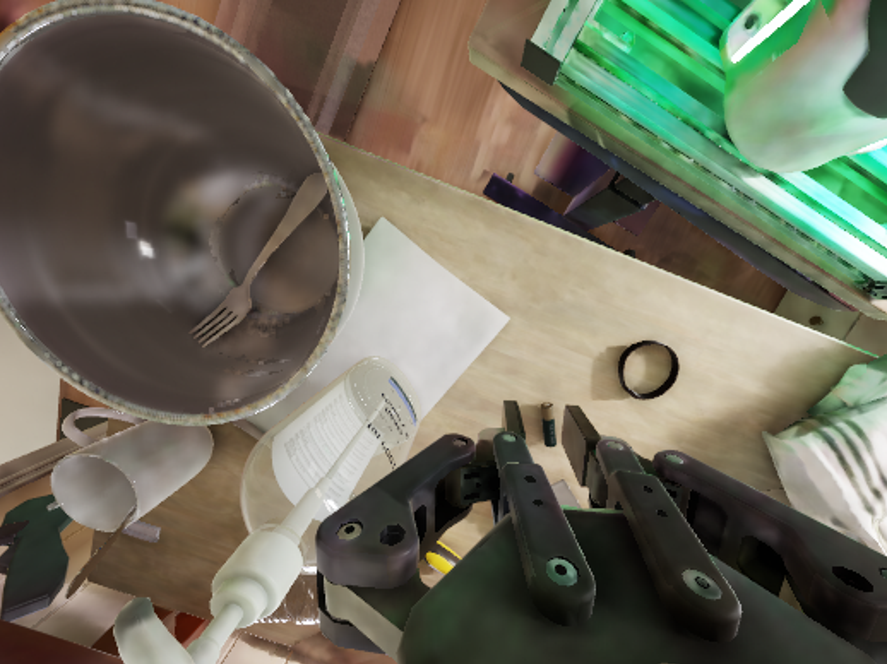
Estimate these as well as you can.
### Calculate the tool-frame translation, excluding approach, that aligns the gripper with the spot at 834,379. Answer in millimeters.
Aligning the claw with the spot at 834,379 in gripper coordinates takes 344 millimeters right and 36 millimeters down.

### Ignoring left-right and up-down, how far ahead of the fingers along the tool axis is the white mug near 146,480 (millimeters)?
87 millimeters ahead.

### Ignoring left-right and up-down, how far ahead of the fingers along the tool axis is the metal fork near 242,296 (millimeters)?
145 millimeters ahead.

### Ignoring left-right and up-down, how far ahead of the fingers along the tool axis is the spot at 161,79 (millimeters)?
91 millimeters ahead.

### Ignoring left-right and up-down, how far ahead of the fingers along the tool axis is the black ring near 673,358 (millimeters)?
187 millimeters ahead.

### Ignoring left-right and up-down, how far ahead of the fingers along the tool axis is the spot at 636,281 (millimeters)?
191 millimeters ahead.

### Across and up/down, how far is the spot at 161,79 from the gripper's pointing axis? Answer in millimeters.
The alignment correction needed for the spot at 161,79 in the tool frame is 261 millimeters left and 209 millimeters up.

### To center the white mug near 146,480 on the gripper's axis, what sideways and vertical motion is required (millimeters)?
Move the gripper 341 millimeters left and 113 millimeters down.

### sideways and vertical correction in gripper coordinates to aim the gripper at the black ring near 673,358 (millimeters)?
To line the gripper up with the black ring near 673,358 in its own frame, it should move 169 millimeters right and 14 millimeters down.

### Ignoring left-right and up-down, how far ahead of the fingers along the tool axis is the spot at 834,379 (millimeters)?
200 millimeters ahead.

